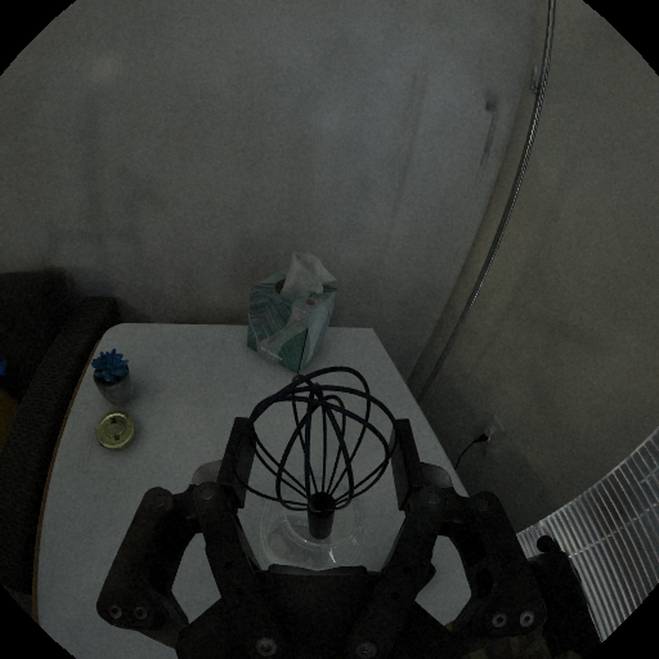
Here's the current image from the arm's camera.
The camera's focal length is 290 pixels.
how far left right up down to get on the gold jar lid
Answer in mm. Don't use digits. Three hundred six millimetres left and one hundred sixty-five millimetres down.
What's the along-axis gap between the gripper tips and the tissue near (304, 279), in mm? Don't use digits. Three hundred forty-five millimetres.
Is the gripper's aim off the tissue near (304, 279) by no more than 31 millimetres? No.
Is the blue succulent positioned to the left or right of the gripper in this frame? Left.
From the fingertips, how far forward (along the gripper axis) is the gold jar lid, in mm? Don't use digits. One hundred one millimetres.
